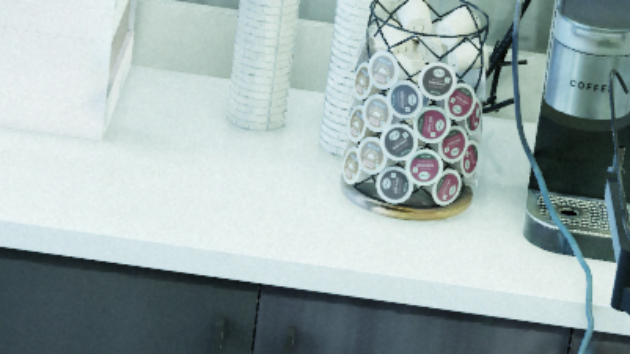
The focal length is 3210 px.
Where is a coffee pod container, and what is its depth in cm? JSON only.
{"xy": [440, 112], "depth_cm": 432.1}
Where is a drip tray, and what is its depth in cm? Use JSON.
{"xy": [542, 241], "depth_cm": 435.7}
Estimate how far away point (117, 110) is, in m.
4.591
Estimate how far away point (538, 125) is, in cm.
440.6
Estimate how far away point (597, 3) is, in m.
4.293
